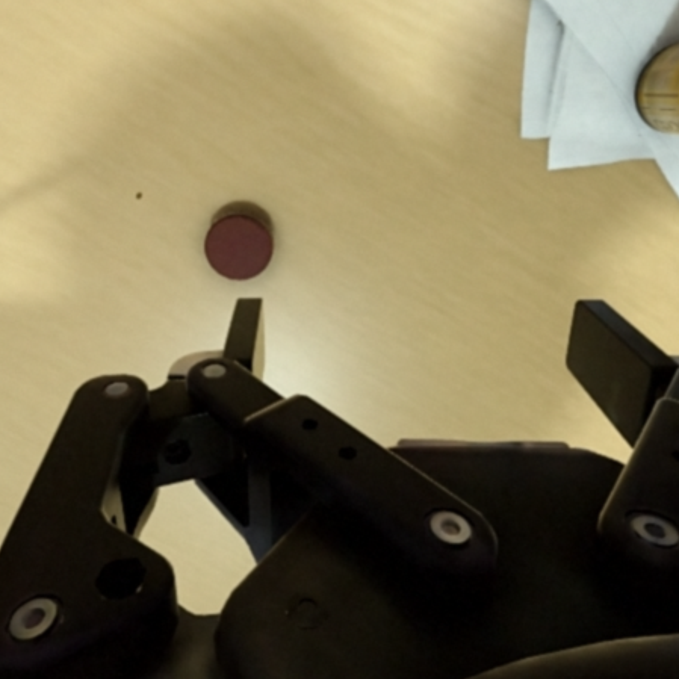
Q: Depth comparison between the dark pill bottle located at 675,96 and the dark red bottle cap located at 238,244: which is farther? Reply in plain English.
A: the dark red bottle cap
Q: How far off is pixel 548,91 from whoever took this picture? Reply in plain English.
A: Estimated at 299mm.
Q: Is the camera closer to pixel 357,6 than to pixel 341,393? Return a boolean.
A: True
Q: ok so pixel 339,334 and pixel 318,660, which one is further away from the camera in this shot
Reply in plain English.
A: Pixel 339,334, by depth.
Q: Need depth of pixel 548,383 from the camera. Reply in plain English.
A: 377mm from the camera.
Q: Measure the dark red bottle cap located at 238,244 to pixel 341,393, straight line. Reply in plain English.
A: About 121mm, straight-line.
